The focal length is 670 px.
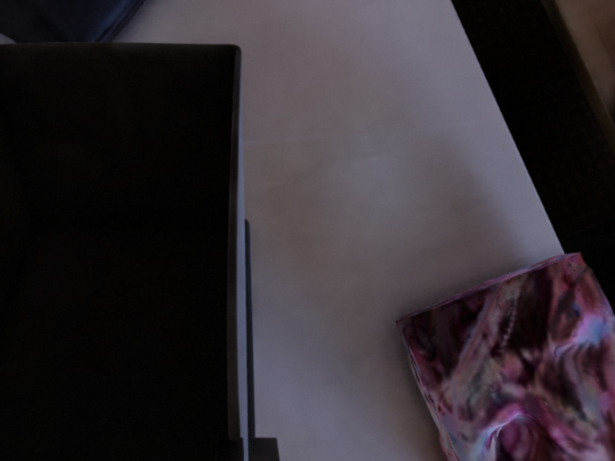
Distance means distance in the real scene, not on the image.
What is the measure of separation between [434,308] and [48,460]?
259 millimetres

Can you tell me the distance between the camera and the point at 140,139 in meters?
0.391

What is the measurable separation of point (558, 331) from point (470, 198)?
119 mm

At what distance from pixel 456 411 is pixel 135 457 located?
0.702ft

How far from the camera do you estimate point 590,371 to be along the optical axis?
0.434 m

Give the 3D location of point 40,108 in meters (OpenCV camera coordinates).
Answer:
(-0.152, -0.070, 0.372)

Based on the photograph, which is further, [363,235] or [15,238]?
[363,235]

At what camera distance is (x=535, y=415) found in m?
0.431

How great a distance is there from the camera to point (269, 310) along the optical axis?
492 millimetres

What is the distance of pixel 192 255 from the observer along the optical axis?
41.9 cm

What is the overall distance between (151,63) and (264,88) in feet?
0.518

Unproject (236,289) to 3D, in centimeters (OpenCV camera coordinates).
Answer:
(-2.5, 2.0, 23.0)

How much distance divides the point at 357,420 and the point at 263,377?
7.4 centimetres

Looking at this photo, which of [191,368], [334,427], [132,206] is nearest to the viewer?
[191,368]

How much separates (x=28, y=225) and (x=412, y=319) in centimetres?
26.2

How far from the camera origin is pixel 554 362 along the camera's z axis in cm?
43.6

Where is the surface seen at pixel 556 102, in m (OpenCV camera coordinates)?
(0.529, -0.272, 1.487)

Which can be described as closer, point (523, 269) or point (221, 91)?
point (221, 91)

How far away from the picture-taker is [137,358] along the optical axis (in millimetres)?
359

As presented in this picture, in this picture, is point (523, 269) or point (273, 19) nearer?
point (523, 269)

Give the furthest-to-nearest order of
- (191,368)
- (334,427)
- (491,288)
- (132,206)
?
1. (334,427)
2. (491,288)
3. (132,206)
4. (191,368)

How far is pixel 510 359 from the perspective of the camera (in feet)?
1.428

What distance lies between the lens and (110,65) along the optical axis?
35.8 centimetres
